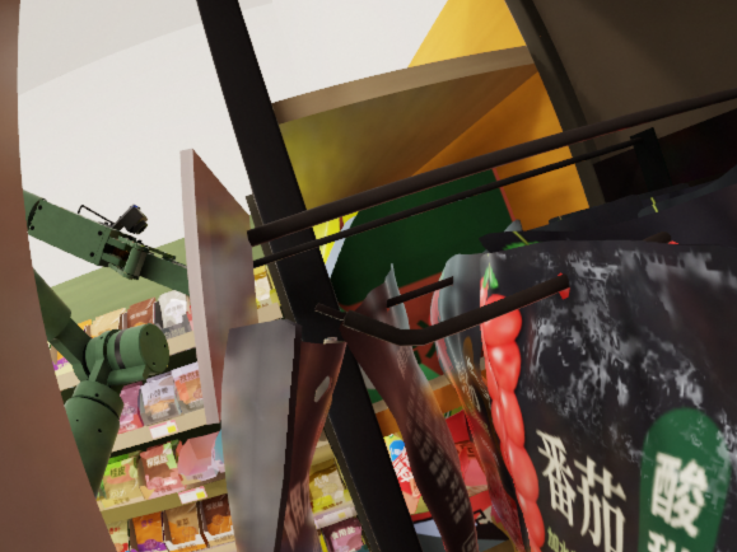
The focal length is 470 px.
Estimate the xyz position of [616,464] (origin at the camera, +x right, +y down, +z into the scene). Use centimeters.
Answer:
(6.4, 4.8, 10.2)

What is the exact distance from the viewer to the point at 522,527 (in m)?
0.200

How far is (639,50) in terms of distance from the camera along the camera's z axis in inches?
11.40

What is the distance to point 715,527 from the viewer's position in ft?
0.217

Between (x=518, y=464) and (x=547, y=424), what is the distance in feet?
0.129

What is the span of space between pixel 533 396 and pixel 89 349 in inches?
23.63

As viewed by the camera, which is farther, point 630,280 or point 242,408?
point 630,280

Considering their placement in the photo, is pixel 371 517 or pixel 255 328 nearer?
pixel 255 328

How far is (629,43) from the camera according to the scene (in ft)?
0.972

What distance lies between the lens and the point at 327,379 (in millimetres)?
145

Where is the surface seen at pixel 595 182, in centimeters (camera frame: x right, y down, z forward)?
(20.6, -8.3, 38.7)

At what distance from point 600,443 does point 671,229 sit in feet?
0.252

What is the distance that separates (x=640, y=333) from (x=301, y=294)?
257 mm

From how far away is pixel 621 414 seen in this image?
0.331ft

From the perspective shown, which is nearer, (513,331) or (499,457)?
(513,331)

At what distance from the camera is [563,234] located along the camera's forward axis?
0.554ft

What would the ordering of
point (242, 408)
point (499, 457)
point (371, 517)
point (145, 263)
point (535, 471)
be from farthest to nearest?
point (145, 263) > point (371, 517) > point (499, 457) > point (535, 471) > point (242, 408)

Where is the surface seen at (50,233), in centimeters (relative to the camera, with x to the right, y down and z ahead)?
(-32.3, -4.2, 40.1)

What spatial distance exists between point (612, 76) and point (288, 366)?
0.392 metres

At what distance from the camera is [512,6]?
391mm

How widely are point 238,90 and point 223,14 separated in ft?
0.232

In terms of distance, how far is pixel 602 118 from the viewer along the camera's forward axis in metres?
0.362

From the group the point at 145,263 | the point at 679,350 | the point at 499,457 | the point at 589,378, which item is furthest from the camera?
the point at 145,263
